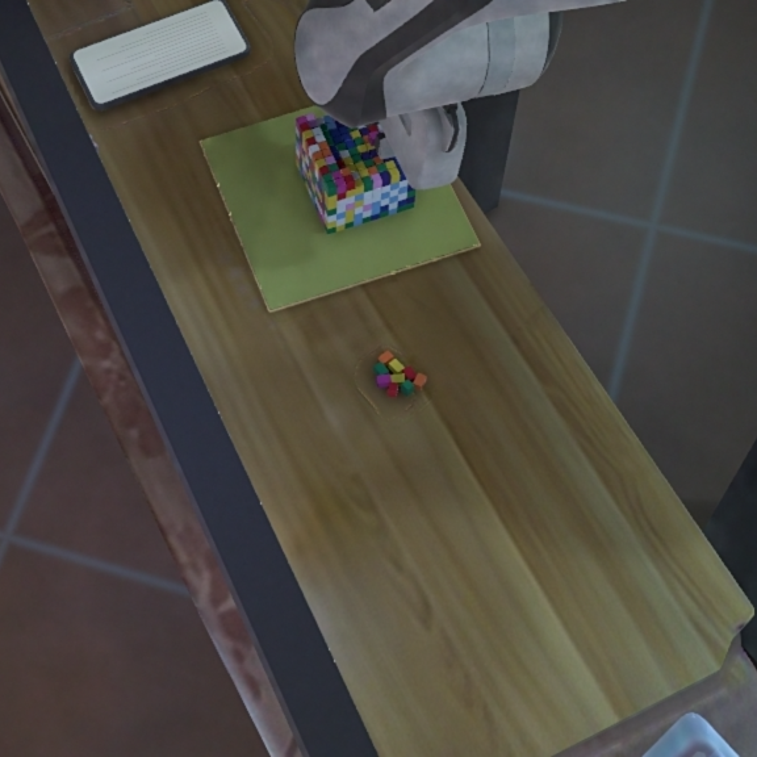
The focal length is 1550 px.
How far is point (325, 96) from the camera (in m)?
1.047
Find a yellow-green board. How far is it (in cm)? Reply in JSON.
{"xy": [258, 204], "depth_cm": 137.0}
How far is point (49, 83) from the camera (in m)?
0.973
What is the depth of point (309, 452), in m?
1.257
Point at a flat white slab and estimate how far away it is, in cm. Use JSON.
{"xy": [116, 58], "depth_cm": 145.5}
